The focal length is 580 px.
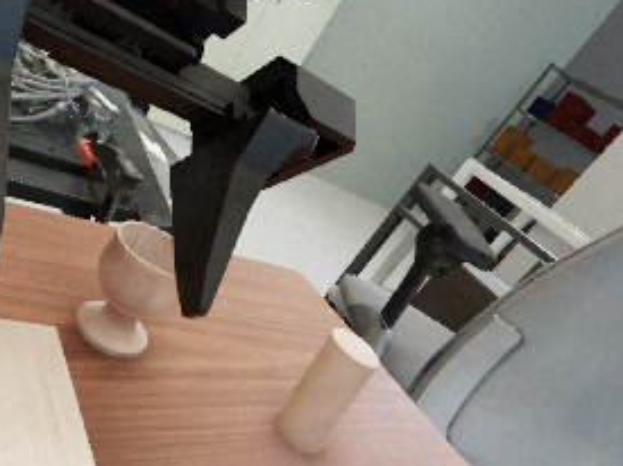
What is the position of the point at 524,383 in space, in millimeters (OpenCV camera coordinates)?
(295, 221, 877)

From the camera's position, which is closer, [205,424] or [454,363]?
[205,424]

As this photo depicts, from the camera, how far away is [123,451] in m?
0.231

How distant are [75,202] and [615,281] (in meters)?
0.664

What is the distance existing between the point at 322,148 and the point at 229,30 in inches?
2.51

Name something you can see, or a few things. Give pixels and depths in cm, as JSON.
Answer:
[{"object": "wooden cylinder", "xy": [336, 356], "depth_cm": 30.8}, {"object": "wooden cup", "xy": [141, 272], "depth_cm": 26.0}]

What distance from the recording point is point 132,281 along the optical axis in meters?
0.261

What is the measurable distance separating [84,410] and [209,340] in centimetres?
12.2

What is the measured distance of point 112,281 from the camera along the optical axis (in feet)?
0.862

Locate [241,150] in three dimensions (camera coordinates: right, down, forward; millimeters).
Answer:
(-26, -28, 206)

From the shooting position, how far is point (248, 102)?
0.234 meters

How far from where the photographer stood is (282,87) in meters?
0.230

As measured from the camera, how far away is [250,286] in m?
0.461

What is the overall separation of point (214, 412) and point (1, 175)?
0.618 feet

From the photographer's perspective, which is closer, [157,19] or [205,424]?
[157,19]

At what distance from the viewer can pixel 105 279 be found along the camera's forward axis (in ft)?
0.870

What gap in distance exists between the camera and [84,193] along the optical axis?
1.614 ft
